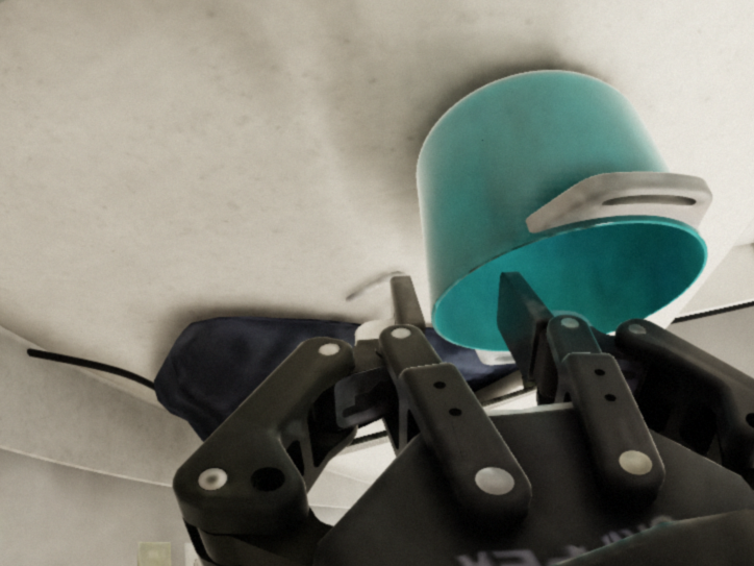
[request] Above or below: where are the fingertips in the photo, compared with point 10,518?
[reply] above
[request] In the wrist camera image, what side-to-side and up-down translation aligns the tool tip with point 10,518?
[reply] 343 mm left, then 255 mm down
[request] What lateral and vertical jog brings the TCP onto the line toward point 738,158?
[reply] 187 mm right, then 48 mm up
